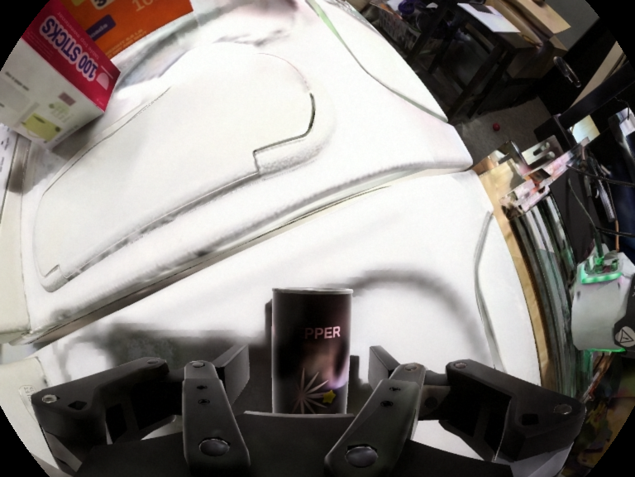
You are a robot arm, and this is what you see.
Compute the depth of point (74, 127) in camera coordinates. Round it.
Answer: From the look of it, point (74, 127) is 15 centimetres from the camera.
For my depth test, please say which of the black wooden stool at (514, 45) and the dark cylindrical container at (307, 348) is the farther object.
Answer: Between the black wooden stool at (514, 45) and the dark cylindrical container at (307, 348), the one lying at greater depth is the black wooden stool.
Report the depth value at the flat white rectangle at (494, 21). Round it.
Answer: In this image, the depth of the flat white rectangle at (494, 21) is roughly 54 centimetres.
Is point (396, 243) less than 9 centimetres away from where the picture was taken?
Answer: No
What's the depth to point (415, 364)? Round it.
Answer: From the lens, point (415, 364) is about 8 centimetres away.
